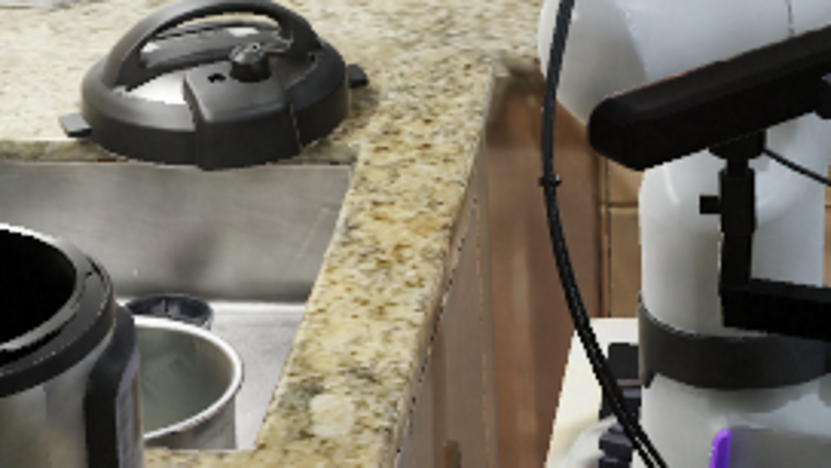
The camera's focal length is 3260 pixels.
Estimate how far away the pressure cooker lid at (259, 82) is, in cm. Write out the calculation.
Actual size ≈ 24.0 cm
Opposite edges: (83, 82), (369, 82)
Apparent size = 369 - 83 = 286 px
Distance = focal length * actual size / apparent size = 3260 * 24.0 / 286 = 273.6 cm
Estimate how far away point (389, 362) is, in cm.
228.1
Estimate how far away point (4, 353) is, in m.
1.900
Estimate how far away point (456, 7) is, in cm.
291.1
